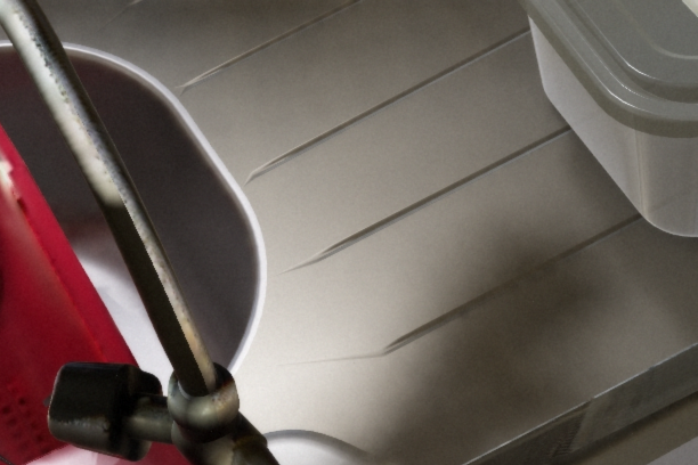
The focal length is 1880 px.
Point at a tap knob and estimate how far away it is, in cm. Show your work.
Position in the image: (79, 406)
Endpoints: (94, 452), (114, 362)
Size in pixels = sqrt((114 - 94)^2 + (452 - 362)^2) = 92 px
Physical size: about 4.0 cm
Distance = focal length * physical size / size in pixels = 1880 * 4.0 / 92 = 81.7 cm
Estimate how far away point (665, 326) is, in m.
0.931
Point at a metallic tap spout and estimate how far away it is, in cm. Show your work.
Position in the image: (88, 127)
Endpoints: (94, 198), (132, 179)
Size in pixels = sqrt((132 - 94)^2 + (198 - 179)^2) = 42 px
Physical size: about 1.6 cm
Distance = focal length * physical size / size in pixels = 1880 * 1.6 / 42 = 71.6 cm
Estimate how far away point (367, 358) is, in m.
0.946
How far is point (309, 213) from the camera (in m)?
1.008
